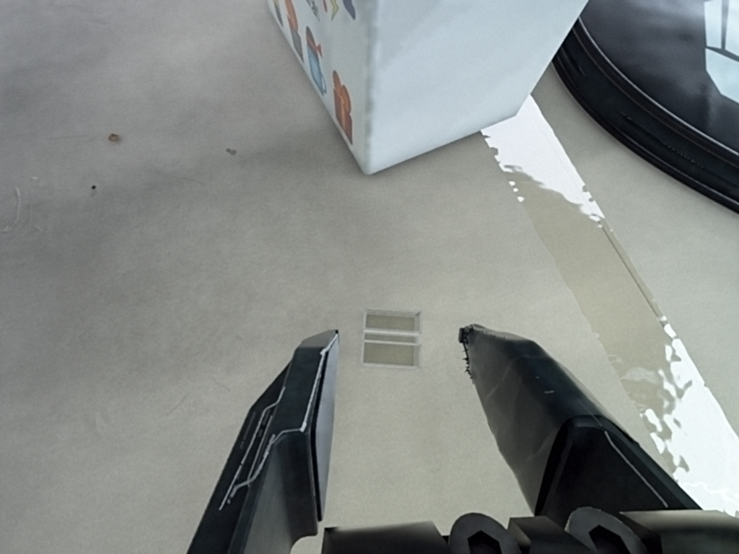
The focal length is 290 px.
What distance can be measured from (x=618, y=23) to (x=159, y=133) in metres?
0.31

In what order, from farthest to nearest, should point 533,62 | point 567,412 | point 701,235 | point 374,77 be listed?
1. point 701,235
2. point 533,62
3. point 374,77
4. point 567,412

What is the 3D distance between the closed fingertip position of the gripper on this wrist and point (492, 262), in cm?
9.7

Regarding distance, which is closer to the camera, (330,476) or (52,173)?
(330,476)

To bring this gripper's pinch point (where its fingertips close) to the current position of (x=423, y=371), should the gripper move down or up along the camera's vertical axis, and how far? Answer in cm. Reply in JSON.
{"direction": "down", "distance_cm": 2.9}

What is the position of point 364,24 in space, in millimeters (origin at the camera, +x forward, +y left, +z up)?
(110, 2, 95)

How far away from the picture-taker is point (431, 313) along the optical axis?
163 mm

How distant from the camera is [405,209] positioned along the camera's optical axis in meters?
0.18

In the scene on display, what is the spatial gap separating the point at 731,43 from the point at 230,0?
13.72 inches

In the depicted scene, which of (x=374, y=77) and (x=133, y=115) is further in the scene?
(x=133, y=115)

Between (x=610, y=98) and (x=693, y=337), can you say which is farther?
(x=610, y=98)

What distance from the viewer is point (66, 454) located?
13.6 cm

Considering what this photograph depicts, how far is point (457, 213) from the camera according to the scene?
18.3 centimetres

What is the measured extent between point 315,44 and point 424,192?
105mm

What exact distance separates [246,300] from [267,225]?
0.153 feet

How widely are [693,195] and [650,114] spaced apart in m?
0.06

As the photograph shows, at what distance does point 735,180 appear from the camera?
7.02 inches

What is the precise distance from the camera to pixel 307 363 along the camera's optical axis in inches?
2.64

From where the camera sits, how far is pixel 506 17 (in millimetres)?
129

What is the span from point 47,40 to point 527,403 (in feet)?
1.20

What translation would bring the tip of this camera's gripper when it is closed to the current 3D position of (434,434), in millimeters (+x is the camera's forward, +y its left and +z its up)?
(40, -21, -57)

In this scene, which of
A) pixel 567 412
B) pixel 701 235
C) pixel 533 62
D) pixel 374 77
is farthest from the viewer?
pixel 701 235

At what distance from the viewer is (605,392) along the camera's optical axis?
0.505 ft

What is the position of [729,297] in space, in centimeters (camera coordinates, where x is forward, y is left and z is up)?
(17.3, -21.2, -1.2)

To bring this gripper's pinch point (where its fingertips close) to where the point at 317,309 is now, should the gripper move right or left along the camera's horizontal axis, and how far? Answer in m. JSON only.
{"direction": "left", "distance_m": 0.039}

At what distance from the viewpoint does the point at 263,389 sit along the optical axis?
0.15 m

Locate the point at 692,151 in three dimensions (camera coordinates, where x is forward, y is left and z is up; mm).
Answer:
(181, -199, 78)
